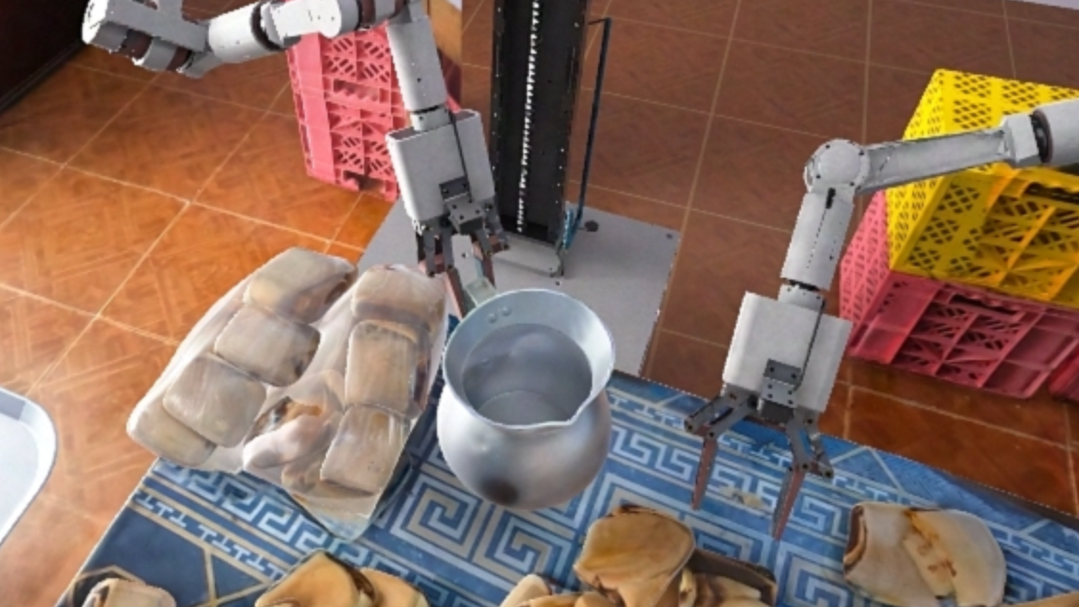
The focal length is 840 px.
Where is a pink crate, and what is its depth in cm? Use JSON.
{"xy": [966, 355], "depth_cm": 176.1}
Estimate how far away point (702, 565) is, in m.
0.81
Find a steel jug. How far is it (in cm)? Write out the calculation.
Pixel: (524, 454)
Endpoints: (515, 509), (537, 289)
Size in pixels = sqrt((537 - 515)^2 + (509 - 289)^2) = 221 px
Actual size ≈ 20.4 cm
Depth = focal length * actual size / size in pixels = 840 * 20.4 / 221 = 77.5 cm
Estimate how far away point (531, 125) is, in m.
1.39
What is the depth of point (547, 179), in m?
1.50
